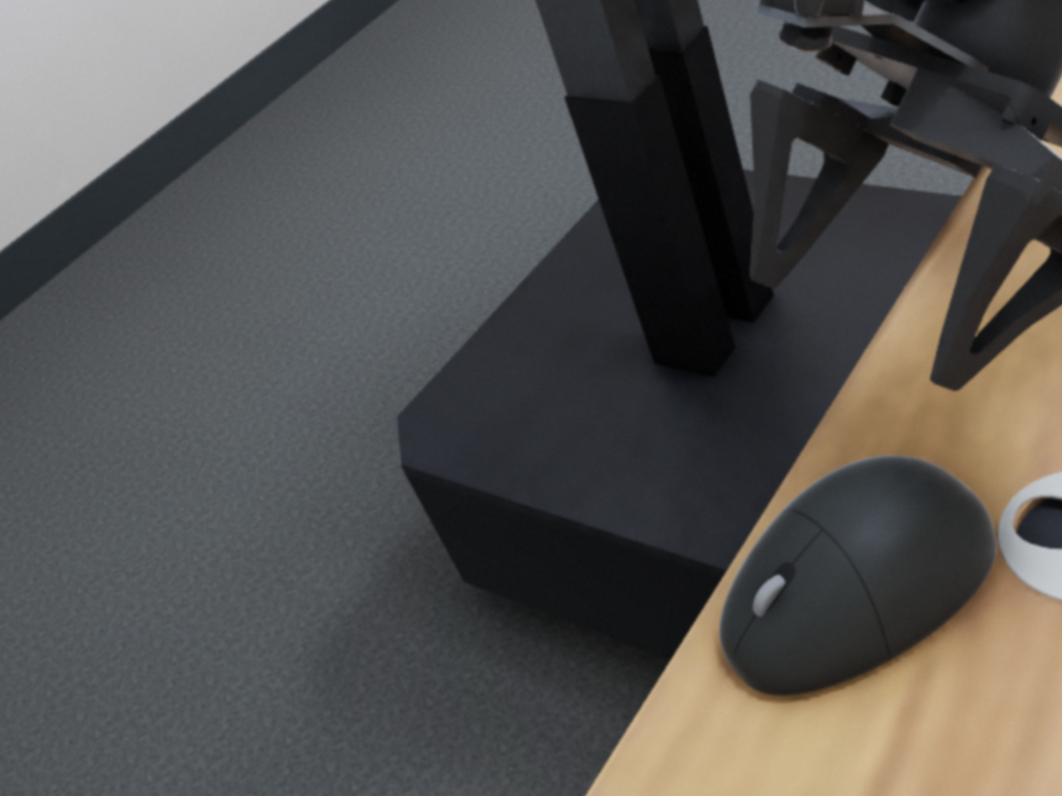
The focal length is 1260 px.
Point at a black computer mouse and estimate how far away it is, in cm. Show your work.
Pixel: (839, 572)
Edges: (728, 661), (969, 489)
Size in pixels = √((969 − 728)² + (661 − 489)²) = 296 px
Actual size ≈ 11.6 cm
Distance from the camera = focal length × actual size / size in pixels = 1260 × 11.6 / 296 = 49.4 cm
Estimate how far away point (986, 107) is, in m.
0.42
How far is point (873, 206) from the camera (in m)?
1.56
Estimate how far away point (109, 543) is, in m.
1.84
